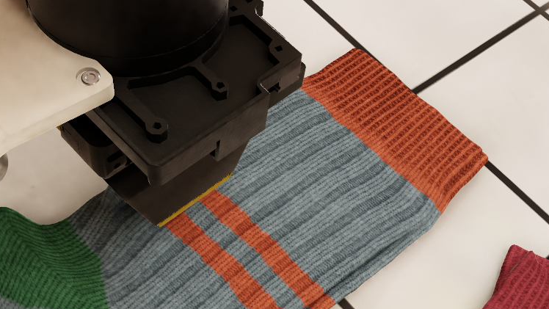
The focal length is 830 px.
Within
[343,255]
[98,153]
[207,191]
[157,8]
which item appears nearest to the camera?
[157,8]

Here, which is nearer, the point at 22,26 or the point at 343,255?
the point at 22,26

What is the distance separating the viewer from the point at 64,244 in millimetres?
311

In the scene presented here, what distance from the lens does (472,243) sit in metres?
0.345

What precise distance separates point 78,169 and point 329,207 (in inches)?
4.15

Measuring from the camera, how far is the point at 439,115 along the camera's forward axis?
14.57 inches

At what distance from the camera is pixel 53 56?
225 millimetres

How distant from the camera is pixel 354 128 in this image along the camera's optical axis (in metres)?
0.361

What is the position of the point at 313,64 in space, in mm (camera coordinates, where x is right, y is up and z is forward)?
(18, 43, 394)

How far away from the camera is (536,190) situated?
0.365 m

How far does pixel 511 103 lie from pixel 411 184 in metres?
0.083

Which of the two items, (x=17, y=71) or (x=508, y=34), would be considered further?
(x=508, y=34)

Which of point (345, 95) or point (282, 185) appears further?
point (345, 95)

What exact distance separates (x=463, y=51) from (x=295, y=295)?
0.169 metres

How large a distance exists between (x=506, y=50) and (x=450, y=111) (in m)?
0.055

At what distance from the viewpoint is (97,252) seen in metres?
0.310

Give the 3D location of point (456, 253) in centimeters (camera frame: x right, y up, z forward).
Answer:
(7.6, -4.1, 34.1)

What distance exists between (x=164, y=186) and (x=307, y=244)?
78 mm

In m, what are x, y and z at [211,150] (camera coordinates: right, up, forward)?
(-0.017, 0.001, 0.231)

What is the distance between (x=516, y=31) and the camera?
1.387 feet

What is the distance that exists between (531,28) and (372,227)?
6.41 inches

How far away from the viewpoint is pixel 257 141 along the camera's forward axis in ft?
1.148

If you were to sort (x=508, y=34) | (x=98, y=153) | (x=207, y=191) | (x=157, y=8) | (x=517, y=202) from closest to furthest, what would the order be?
(x=157, y=8) → (x=98, y=153) → (x=207, y=191) → (x=517, y=202) → (x=508, y=34)
